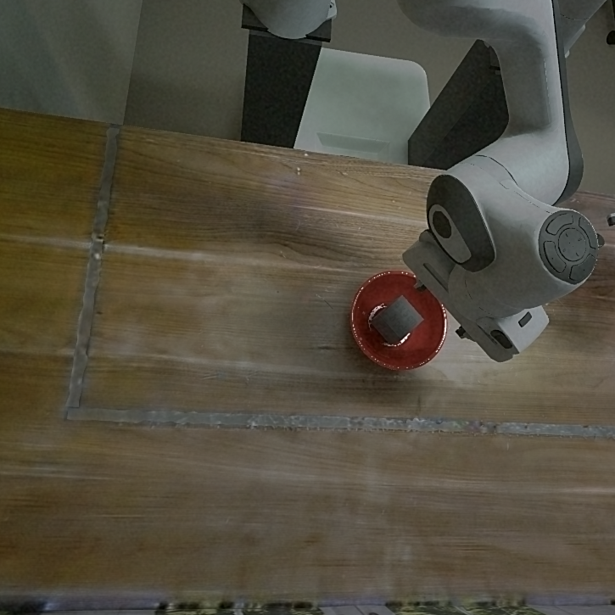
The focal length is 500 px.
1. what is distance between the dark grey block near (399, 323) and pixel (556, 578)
Approx. 0.487 metres.
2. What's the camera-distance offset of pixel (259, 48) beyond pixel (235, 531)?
Approx. 0.226 metres.
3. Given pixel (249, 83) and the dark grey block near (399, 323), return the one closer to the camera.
The dark grey block near (399, 323).
